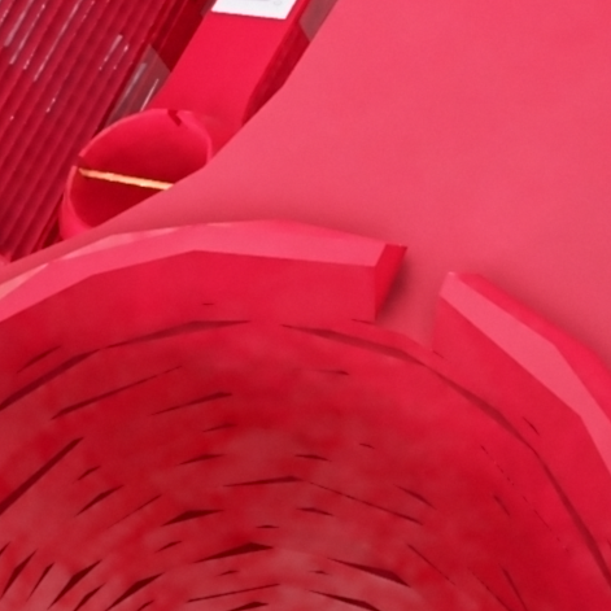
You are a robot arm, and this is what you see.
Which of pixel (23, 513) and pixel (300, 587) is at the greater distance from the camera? Pixel (300, 587)
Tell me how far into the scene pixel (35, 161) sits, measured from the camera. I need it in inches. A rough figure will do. 10 inches
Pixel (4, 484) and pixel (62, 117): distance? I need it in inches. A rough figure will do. 8 inches
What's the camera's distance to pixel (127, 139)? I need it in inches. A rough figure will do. 11 inches
